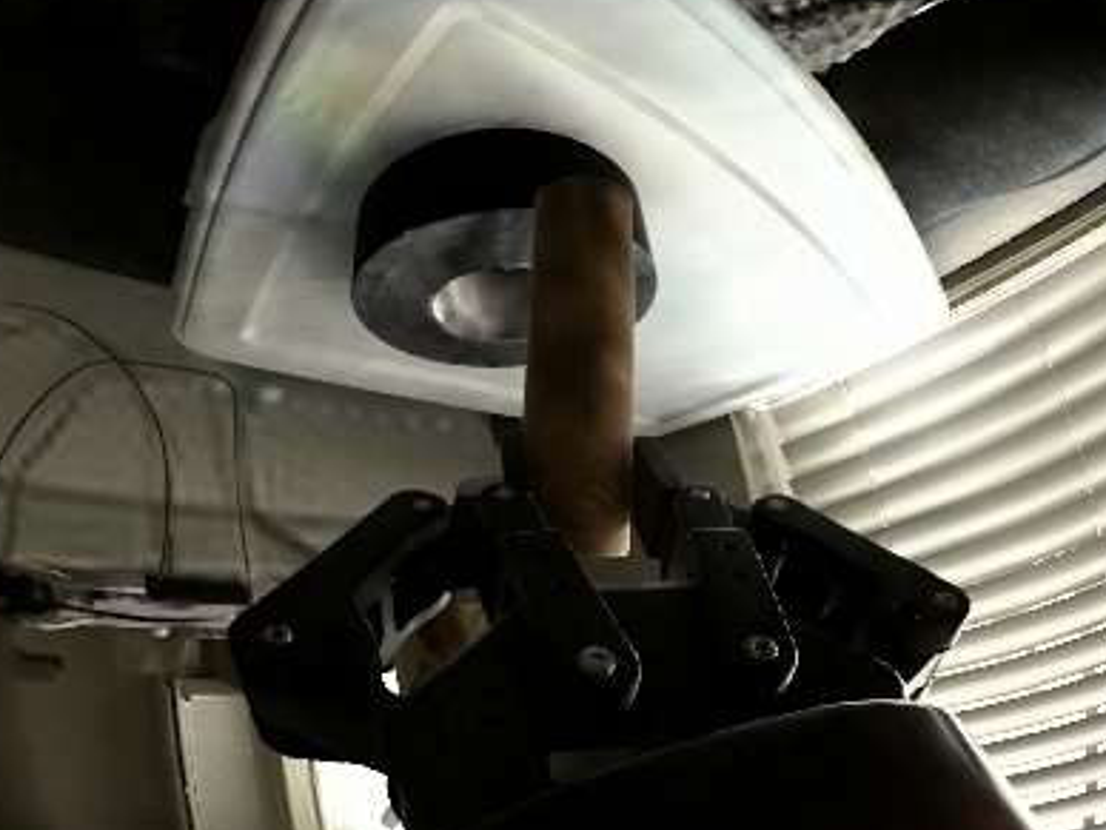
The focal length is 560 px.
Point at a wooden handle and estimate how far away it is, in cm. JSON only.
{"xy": [588, 474], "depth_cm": 14.8}
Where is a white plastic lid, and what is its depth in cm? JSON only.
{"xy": [391, 64], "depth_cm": 18.9}
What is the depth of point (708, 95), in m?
0.206
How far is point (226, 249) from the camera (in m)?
0.284
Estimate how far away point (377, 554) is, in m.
0.096
